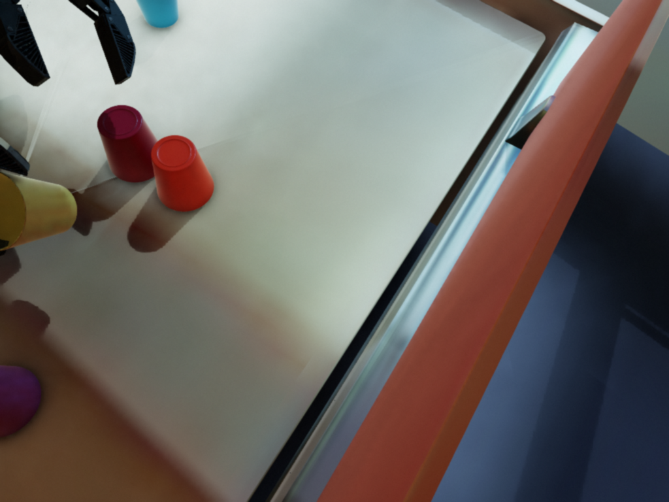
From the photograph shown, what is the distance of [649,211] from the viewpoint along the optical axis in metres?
1.625

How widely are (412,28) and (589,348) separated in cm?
107.7

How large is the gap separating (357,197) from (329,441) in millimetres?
328

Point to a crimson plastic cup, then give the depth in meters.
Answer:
(123, 132), 0.585 meters

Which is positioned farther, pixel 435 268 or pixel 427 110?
pixel 427 110

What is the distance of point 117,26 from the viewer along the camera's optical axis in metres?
0.535

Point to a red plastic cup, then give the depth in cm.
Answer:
(181,157), 57.9 cm

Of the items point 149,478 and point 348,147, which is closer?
point 149,478

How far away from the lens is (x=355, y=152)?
706 millimetres

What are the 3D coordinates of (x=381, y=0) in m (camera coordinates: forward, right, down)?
(0.840, 0.083, -0.439)

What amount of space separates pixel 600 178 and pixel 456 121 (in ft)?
3.845

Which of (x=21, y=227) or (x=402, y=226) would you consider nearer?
(x=21, y=227)

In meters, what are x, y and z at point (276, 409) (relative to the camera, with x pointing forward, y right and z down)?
(0.552, -0.067, 0.182)

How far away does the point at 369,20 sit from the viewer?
81.7 centimetres

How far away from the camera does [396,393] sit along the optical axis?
1.202 ft

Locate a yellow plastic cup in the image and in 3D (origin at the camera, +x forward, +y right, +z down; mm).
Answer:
(21, 198), at (504, -329, -55)

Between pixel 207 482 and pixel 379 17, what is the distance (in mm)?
750

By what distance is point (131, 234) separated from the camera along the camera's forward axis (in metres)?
0.619

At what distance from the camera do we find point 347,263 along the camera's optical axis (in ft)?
2.081

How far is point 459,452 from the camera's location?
1.250m
